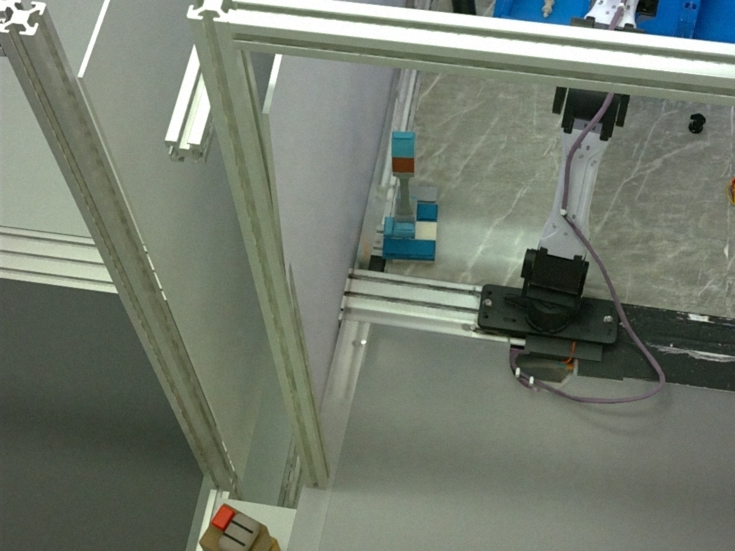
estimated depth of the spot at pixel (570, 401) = 172 cm.
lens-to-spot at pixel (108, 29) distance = 98 cm.
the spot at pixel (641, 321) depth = 177 cm.
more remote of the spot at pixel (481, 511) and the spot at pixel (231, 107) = The spot at pixel (481, 511).
